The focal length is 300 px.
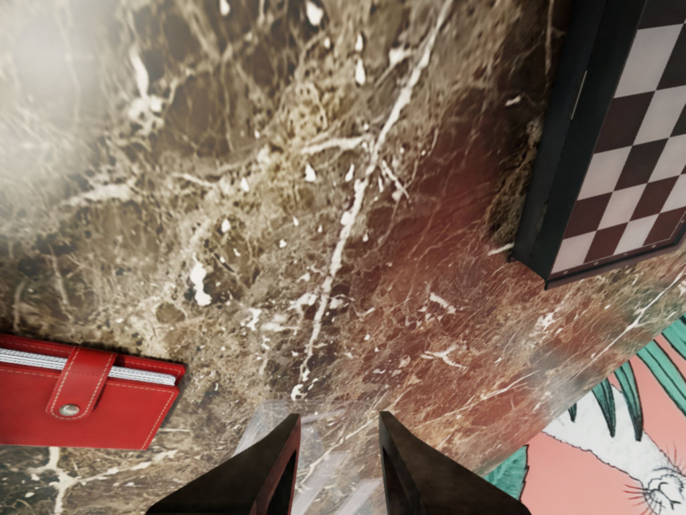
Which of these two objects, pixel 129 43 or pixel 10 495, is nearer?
pixel 129 43

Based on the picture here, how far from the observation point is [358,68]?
5.76 inches

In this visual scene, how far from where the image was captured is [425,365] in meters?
0.30

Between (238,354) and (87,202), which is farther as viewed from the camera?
(238,354)

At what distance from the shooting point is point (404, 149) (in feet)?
0.57

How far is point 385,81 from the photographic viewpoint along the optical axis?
153 mm

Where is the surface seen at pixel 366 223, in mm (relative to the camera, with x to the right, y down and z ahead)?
(15, -22, 194)

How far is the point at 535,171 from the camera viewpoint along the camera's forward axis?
20.3cm

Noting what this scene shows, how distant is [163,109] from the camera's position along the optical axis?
0.13 m

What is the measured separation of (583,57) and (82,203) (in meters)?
0.26

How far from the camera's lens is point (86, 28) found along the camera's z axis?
114 mm

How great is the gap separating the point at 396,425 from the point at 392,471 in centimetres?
1.9

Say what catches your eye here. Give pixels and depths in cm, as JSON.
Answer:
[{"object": "red card holder", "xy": [122, 390], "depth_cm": 18.8}]

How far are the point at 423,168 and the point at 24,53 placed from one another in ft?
0.60

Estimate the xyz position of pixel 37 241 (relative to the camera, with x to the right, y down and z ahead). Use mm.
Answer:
(-148, -8, 147)

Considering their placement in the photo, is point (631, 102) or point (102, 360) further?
point (102, 360)

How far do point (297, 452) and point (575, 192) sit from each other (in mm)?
204

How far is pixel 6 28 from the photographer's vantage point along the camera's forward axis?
4.28 inches
